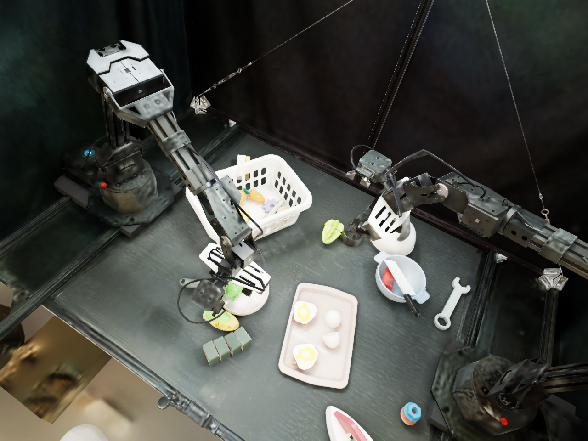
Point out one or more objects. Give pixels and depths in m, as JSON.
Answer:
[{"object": "wrench", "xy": [448, 308], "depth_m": 0.892}]

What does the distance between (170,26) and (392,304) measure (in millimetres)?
928

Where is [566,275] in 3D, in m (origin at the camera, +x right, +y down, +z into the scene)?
(0.712, 0.145, 0.952)

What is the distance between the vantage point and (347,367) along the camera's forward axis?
0.772m

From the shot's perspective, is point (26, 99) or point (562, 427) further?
point (26, 99)

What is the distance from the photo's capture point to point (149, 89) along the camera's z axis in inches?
23.85

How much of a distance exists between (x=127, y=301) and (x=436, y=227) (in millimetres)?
836

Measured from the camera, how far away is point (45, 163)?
882 millimetres

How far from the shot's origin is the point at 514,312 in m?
0.926

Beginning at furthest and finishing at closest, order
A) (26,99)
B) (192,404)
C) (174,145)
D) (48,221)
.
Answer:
(48,221), (26,99), (192,404), (174,145)

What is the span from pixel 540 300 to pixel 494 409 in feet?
1.424

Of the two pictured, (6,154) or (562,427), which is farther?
(6,154)

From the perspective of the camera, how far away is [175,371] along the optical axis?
0.733m

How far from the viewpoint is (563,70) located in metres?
0.686

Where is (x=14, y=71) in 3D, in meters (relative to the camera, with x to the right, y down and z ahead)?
(-0.596, -0.317, 0.779)

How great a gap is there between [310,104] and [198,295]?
0.623m

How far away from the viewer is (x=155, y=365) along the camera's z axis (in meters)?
0.734

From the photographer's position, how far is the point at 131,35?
0.884 m
